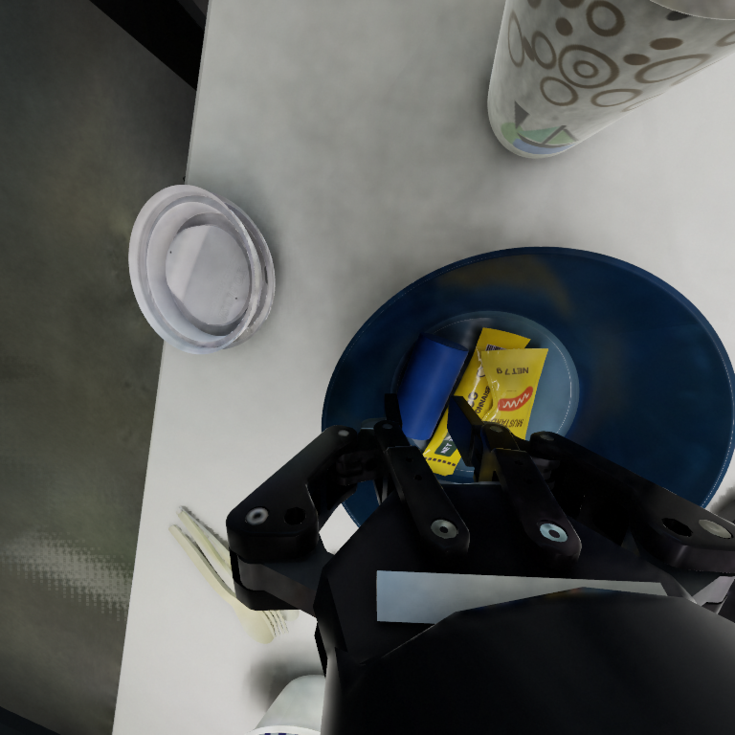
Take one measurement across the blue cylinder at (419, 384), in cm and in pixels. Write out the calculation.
Actual size ~ 2.9 cm
Edges: (402, 378), (448, 396)
Size in pixels = sqrt((448 - 402)**2 + (396 - 378)**2) = 49 px
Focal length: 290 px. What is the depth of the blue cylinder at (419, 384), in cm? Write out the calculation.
Depth = focal length * actual size / size in pixels = 290 * 2.9 / 49 = 17.2 cm
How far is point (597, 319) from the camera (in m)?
0.143
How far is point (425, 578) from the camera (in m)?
0.061
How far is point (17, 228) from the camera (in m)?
1.166
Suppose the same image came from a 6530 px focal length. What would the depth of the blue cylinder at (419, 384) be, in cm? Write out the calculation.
Depth = focal length * actual size / size in pixels = 6530 * 2.9 / 49 = 386.5 cm
